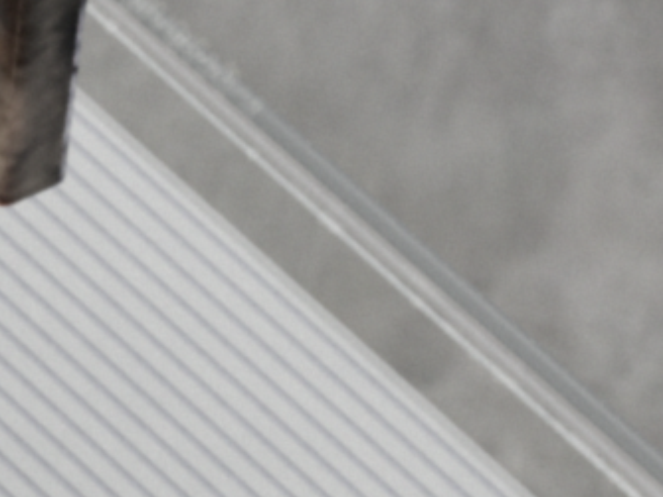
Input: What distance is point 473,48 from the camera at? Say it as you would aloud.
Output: Twenty inches
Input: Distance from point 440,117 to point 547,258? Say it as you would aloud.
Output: One inch
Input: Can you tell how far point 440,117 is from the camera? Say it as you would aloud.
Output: Twenty inches
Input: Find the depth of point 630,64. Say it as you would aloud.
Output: Twenty inches
